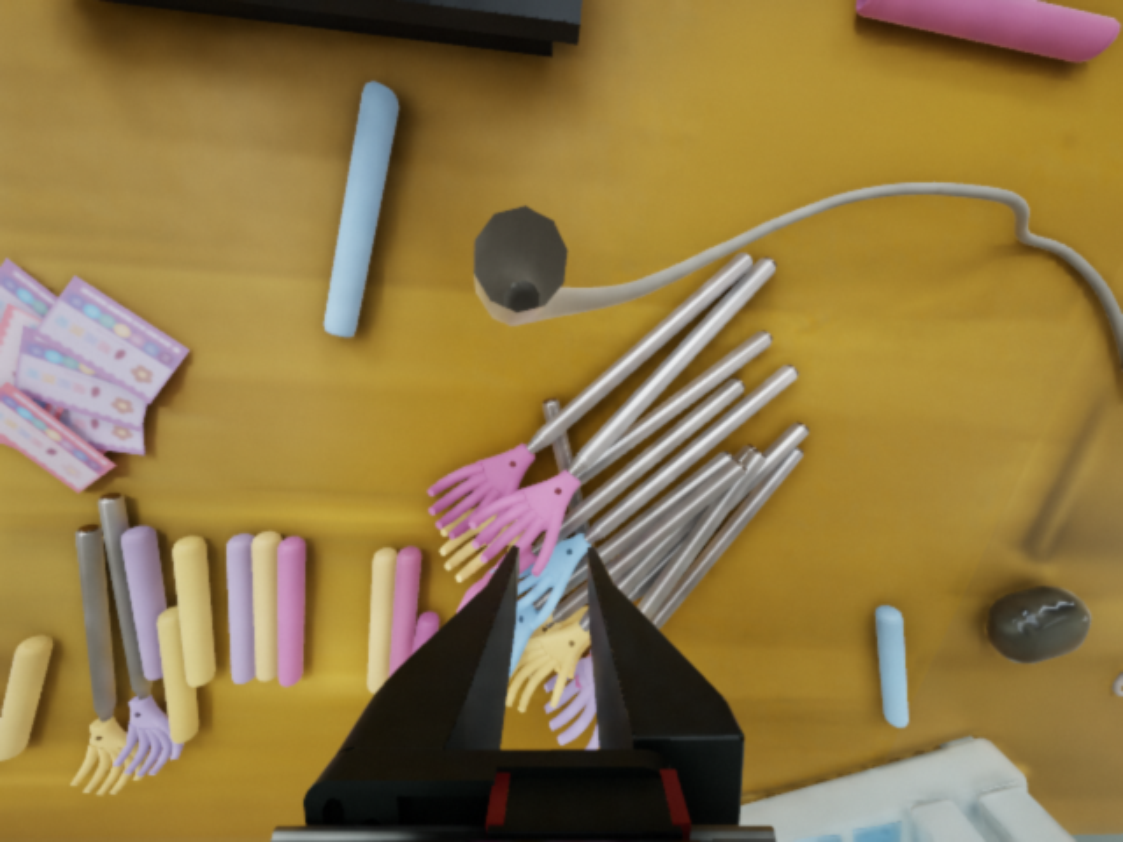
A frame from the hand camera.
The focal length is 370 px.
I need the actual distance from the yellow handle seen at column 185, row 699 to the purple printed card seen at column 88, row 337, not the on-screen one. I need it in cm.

22.3 cm

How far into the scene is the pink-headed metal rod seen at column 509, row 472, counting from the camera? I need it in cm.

18.8 cm

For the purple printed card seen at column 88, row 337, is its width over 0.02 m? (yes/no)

yes

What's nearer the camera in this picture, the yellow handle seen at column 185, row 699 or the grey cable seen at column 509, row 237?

the grey cable

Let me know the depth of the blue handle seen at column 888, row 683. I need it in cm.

25.3 cm

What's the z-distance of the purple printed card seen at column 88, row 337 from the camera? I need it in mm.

174 mm

